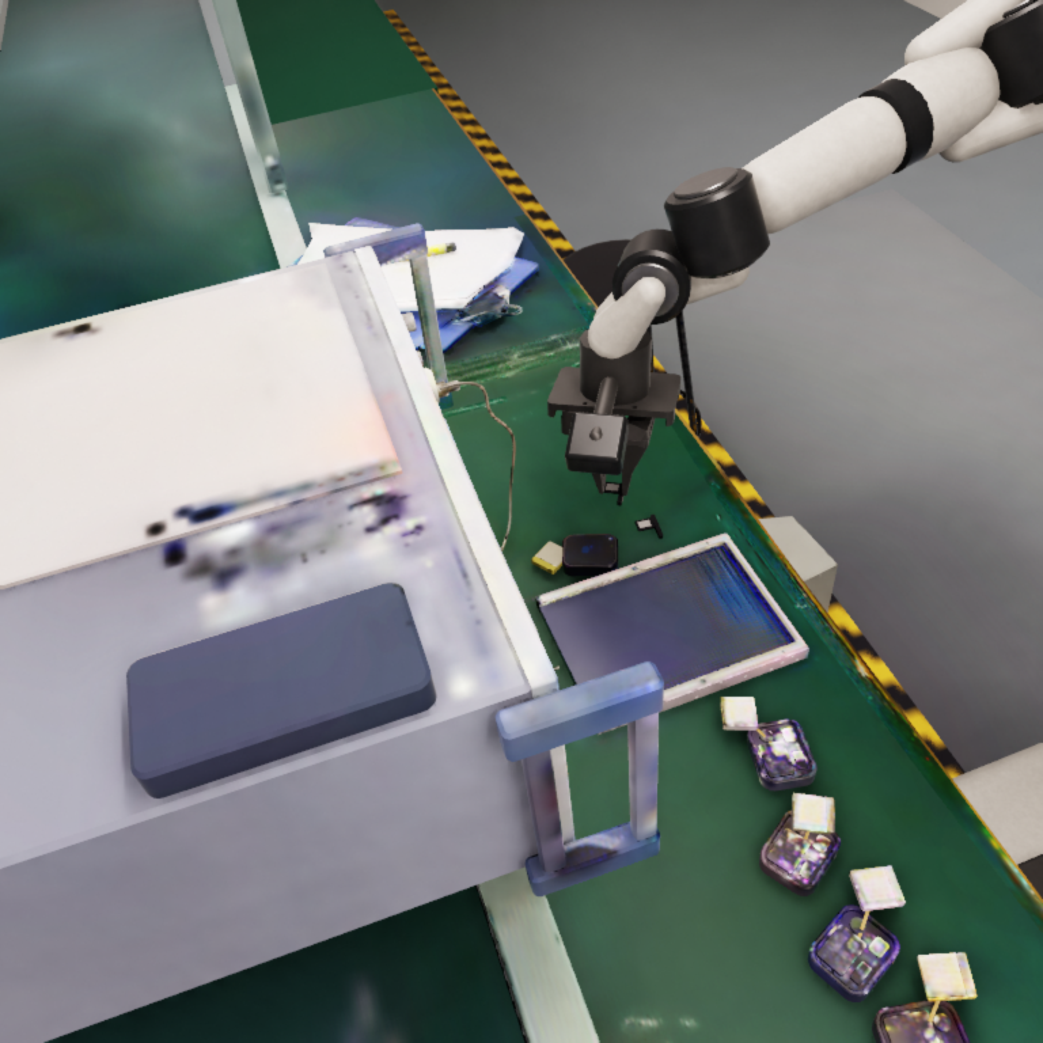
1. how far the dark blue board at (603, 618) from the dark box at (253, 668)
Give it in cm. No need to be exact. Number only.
41
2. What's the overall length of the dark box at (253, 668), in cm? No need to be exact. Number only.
13
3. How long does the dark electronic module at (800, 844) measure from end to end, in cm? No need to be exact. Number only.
7
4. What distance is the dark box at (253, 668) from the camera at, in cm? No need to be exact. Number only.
43
